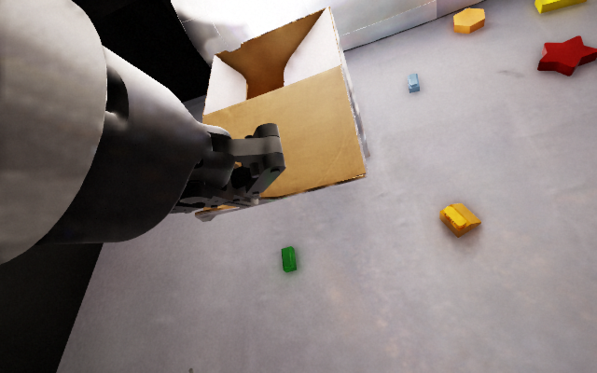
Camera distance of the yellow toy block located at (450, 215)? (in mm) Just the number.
349
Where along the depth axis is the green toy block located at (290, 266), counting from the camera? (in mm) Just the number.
402
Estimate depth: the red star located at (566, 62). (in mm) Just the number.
405
